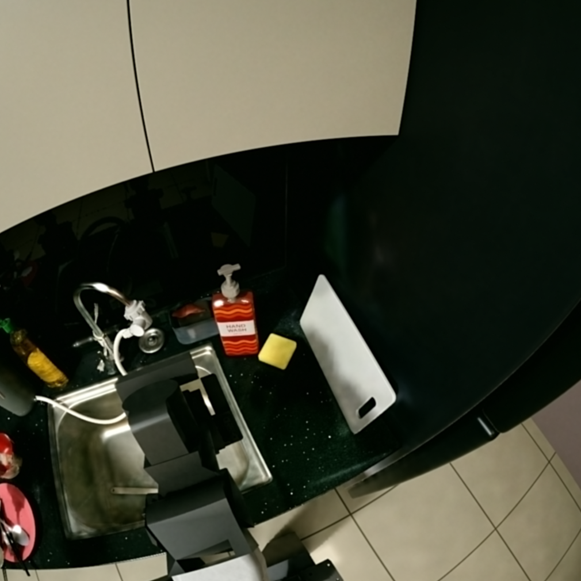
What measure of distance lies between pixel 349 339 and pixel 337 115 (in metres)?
0.448

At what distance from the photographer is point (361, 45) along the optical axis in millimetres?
236

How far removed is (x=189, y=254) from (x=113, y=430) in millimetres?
639

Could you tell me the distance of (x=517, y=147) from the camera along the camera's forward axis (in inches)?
8.21

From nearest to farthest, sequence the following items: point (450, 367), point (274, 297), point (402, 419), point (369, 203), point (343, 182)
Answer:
point (450, 367)
point (369, 203)
point (343, 182)
point (402, 419)
point (274, 297)

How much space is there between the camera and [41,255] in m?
0.504

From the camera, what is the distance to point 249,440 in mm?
627

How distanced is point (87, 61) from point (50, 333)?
2.551 ft

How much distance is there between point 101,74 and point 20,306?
2.284ft

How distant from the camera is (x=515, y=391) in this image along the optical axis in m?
0.290

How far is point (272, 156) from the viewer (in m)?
0.651

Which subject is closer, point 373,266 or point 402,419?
point 373,266

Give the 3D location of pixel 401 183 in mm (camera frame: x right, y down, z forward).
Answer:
(158, -152, 384)

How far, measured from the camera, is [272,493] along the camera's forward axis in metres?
0.522

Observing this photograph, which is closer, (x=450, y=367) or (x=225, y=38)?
(x=225, y=38)

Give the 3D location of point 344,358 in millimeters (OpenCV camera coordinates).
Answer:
(119, 151, 637)

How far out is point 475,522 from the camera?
3.255 feet

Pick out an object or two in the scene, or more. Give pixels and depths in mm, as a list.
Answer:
- white cutting board [338,359]: 659 mm
- bottle [44,359]: 568 mm
